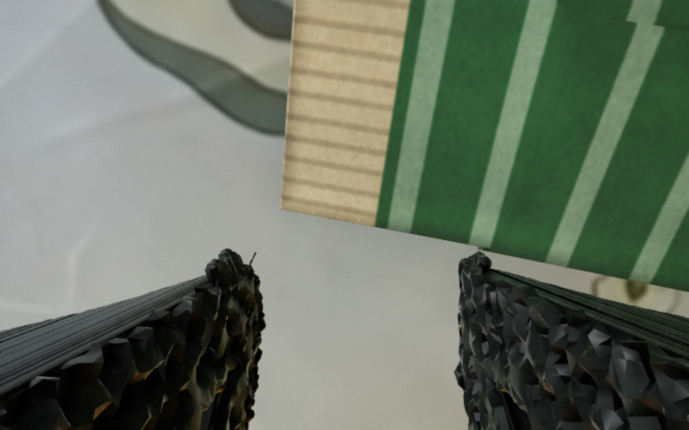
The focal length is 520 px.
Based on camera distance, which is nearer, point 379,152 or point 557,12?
point 557,12

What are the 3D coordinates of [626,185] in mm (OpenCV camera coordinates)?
(81, -8, 150)

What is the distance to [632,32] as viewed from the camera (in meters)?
0.13

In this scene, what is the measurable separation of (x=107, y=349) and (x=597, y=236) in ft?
0.50

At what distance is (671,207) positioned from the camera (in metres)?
0.15

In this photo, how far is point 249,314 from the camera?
8.0cm

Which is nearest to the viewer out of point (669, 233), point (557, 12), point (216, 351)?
point (216, 351)

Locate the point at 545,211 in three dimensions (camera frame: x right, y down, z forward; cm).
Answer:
(6.0, -0.1, 15.6)

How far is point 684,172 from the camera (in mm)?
146

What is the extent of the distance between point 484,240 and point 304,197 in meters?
0.06

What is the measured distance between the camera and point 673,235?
15.4cm

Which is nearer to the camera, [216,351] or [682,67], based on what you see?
[216,351]

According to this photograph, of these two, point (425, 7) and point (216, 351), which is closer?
point (216, 351)

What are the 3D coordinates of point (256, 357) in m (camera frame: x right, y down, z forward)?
(-0.014, 0.023, 0.083)

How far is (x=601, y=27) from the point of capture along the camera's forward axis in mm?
133

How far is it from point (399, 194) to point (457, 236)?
0.90 inches

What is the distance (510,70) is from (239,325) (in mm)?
108

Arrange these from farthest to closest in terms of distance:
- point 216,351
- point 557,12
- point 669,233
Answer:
1. point 669,233
2. point 557,12
3. point 216,351

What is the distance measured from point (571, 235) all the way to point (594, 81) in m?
0.05

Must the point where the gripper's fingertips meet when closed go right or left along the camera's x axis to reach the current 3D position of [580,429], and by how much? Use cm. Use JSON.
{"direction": "right", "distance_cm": 1.8}

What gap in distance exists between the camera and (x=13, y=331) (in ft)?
0.13

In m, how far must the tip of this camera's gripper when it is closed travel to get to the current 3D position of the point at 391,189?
0.08

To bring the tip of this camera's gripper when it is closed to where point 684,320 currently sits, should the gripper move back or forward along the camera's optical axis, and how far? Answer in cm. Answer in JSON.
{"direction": "back", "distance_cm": 4.2}

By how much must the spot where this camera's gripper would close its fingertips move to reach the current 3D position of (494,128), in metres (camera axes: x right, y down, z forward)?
(0.041, -0.039, 0.064)

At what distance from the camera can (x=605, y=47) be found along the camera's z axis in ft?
0.44

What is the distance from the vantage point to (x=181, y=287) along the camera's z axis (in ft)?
0.20
